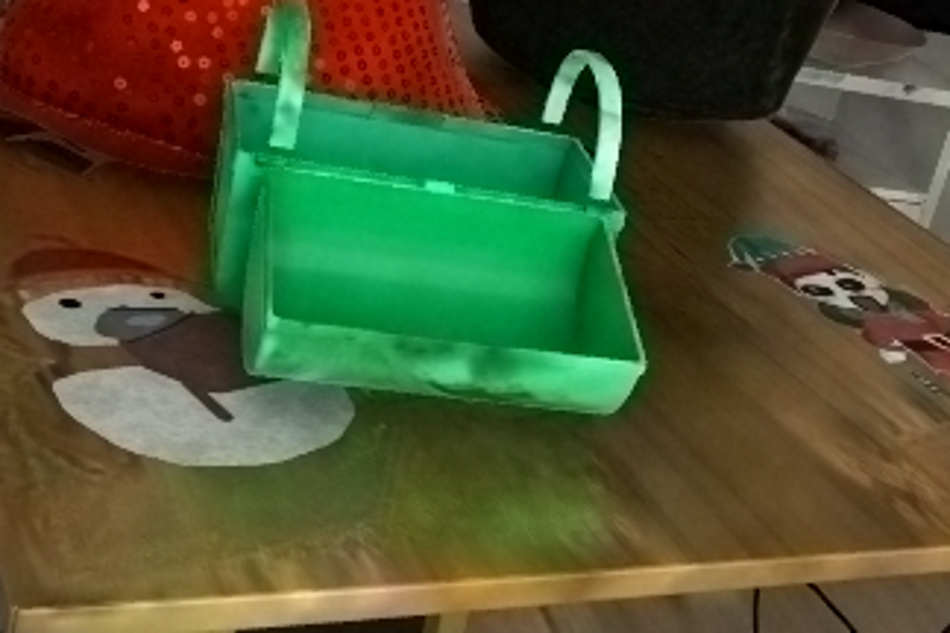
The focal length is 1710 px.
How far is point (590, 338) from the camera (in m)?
0.581
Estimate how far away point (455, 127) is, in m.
0.653
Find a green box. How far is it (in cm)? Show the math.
Location: (414, 262)
Edge pixels: (214, 177), (624, 224)
Size in pixels = √((624 - 214)² + (224 - 177)²) = 413 px
True size ≈ 14.4 cm
Depth = focal length × true size / size in pixels = 1710 × 14.4 / 413 = 59.6 cm
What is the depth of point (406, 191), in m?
0.573
